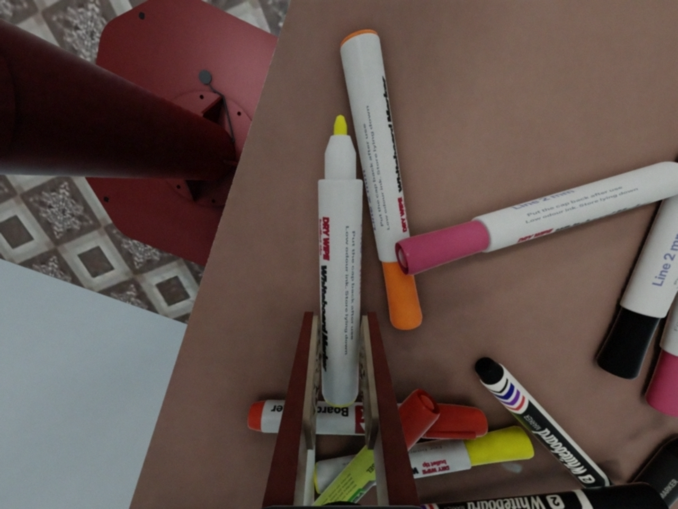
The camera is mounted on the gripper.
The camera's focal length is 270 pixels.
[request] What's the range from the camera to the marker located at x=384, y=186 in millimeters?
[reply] Looks like 115 millimeters.
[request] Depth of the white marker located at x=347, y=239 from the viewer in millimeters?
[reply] Roughly 95 millimeters.
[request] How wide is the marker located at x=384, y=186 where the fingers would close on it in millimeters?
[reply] It measures about 16 millimeters.
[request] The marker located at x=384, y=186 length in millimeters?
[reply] It comes to about 92 millimeters.
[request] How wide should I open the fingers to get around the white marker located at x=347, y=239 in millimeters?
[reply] Approximately 16 millimeters.
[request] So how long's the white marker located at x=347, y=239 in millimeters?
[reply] About 113 millimeters.
